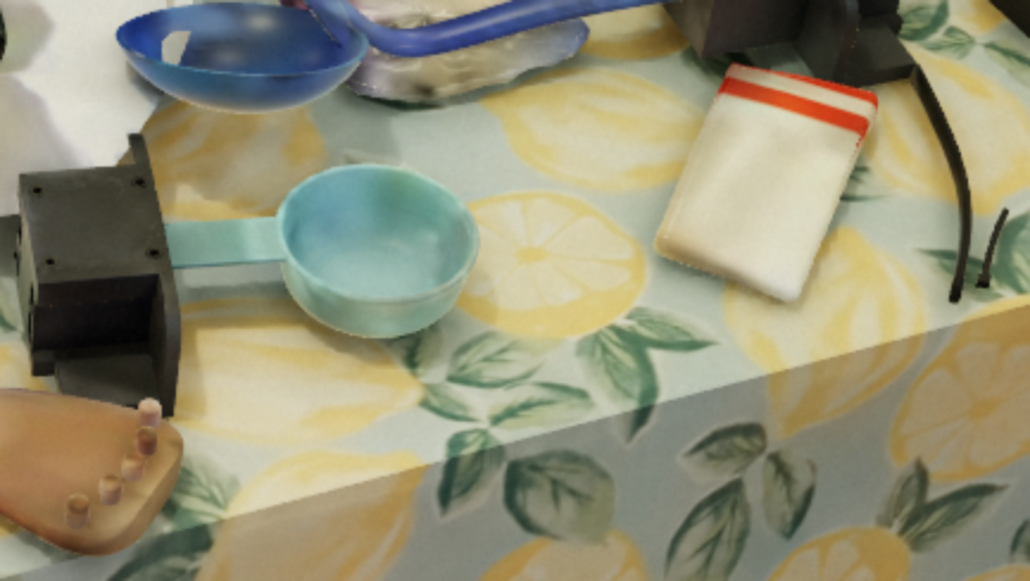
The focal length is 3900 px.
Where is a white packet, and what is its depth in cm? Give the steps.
Position in the image: (783, 191)
Endpoints: (695, 143), (837, 204)
Span in the image = sqrt((837 - 695)**2 + (204 - 143)**2) = 155 px
Real span ~ 5.4 cm
Depth = focal length * real span / span in the image = 3900 * 5.4 / 155 = 135.9 cm
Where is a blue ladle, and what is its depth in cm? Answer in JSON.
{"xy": [267, 77], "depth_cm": 129.9}
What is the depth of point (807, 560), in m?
1.392
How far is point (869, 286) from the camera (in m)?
1.353
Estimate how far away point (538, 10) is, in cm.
139.3
